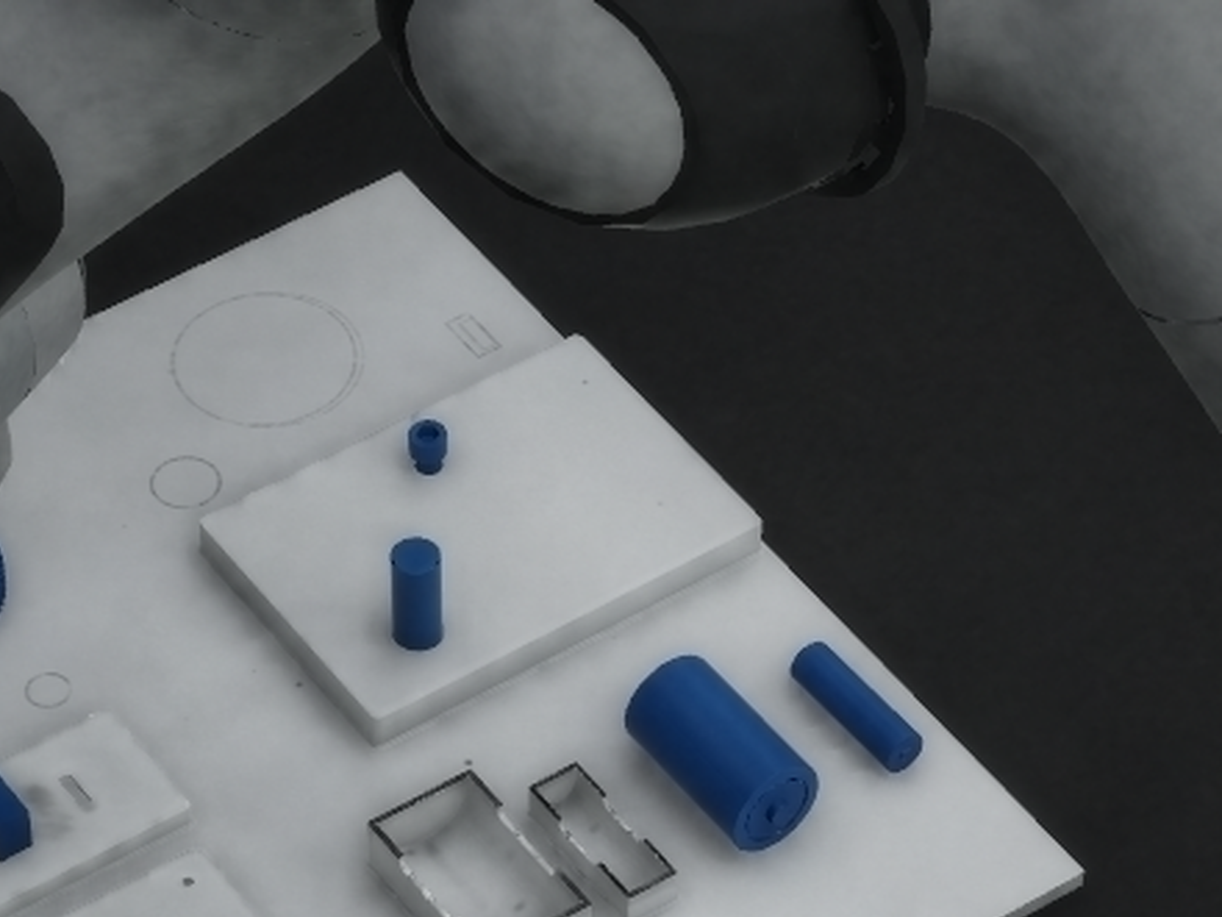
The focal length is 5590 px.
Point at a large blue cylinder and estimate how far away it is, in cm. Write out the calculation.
Pixel: (767, 785)
Edge pixels: (645, 678), (795, 828)
Size in the image = √((795 - 645)² + (828 - 678)²) = 212 px
True size ≈ 6.6 cm
Depth = focal length × true size / size in the image = 5590 × 6.6 / 212 = 174.0 cm
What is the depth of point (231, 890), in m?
1.72
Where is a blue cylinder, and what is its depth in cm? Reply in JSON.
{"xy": [423, 596], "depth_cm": 175.7}
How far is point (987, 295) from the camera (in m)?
1.90
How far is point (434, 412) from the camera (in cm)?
184.3
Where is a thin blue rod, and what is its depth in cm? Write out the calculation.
Pixel: (823, 676)
Edge pixels: (800, 650), (913, 764)
Size in the image = √((913 - 800)² + (764 - 650)²) = 161 px
True size ≈ 5.2 cm
Depth = focal length × true size / size in the image = 5590 × 5.2 / 161 = 180.5 cm
